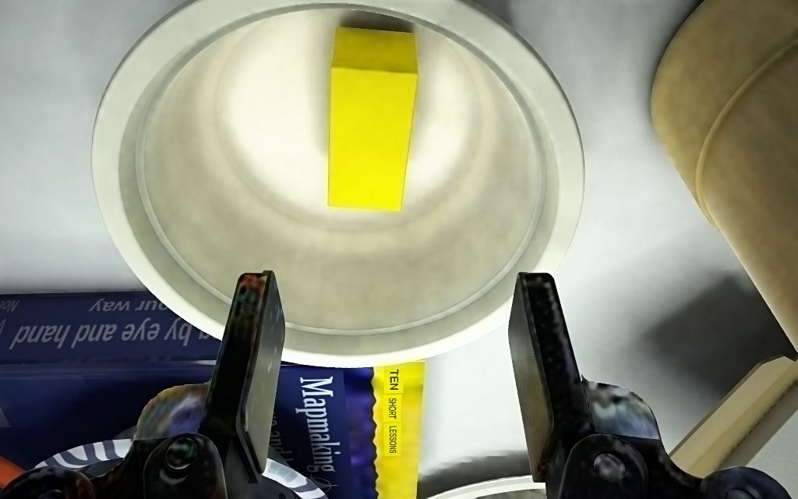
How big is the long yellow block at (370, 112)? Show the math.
Actual size ≈ 6.3 cm
Edges: (362, 208), (377, 30)
Size in pixels = √((377 - 362)² + (208 - 30)²) = 179 px
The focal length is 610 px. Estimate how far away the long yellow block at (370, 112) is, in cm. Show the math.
Distance = focal length · actual size / size in pixels = 610 · 6.3 / 179 = 21.5 cm
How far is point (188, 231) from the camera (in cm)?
22.5
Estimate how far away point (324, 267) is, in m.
0.26
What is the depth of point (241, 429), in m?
0.10
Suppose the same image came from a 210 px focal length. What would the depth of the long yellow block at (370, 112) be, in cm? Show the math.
Distance = focal length · actual size / size in pixels = 210 · 6.3 / 179 = 7.4 cm
